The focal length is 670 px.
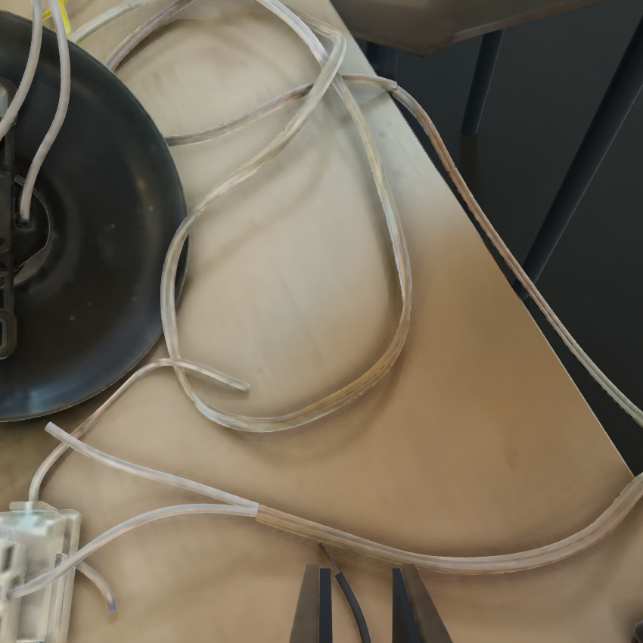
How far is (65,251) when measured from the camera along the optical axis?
261 millimetres

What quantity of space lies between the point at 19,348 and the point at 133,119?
101mm

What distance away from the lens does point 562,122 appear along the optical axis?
4.187 feet

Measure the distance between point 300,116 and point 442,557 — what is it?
18.5cm

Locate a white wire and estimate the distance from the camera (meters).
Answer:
(124, 387), 0.260 meters

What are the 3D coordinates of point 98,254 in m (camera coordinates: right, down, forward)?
(-0.088, -0.026, 0.266)

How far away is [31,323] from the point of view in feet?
0.819

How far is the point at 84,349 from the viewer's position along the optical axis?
0.855 feet

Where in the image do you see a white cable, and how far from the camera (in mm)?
(567,549), 215 mm

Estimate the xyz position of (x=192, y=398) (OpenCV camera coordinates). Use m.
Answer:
(-0.050, 0.030, 0.257)

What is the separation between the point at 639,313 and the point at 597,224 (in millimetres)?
179

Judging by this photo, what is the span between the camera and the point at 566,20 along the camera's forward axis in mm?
1395

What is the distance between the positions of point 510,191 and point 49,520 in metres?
1.117

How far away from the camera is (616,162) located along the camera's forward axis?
1.232 meters

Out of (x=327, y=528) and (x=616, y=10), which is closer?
(x=327, y=528)

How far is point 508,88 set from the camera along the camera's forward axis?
51.80 inches

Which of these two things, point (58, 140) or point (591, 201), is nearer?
point (58, 140)

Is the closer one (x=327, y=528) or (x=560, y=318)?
(x=327, y=528)

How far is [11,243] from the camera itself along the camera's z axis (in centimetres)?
24.2
